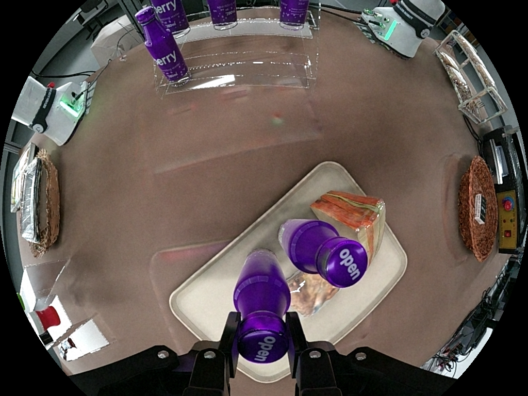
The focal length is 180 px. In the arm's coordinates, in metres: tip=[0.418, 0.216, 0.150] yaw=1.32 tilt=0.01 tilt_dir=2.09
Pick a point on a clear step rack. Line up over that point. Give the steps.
Clear step rack: pixel (281, 71)
Spot straight below the gripper: (262, 271)
Gap right in the image: about 0.037 m
Gap up in the image: about 0.353 m
Image right, in the arm's axes = (cos(yaw), sin(yaw)) = (cos(1.32), sin(1.32)) = (0.248, 0.969)
Image up, in the arm's axes = (-sin(yaw), cos(yaw)) = (-0.969, 0.248)
Move = gap right * image right + gap up * image up = 0.037 * (0.248, 0.969) + 0.353 * (-0.969, 0.248) = (-0.333, 0.123) m
Target = tip + move = (0.418, 0.216) + (-0.333, 0.123) = (0.085, 0.339) m
Distance to move = sqrt((-0.333)^2 + 0.123^2) = 0.355 m
Lined up to begin with (within 0.02 m)? 0.355 >= 0.02, so no
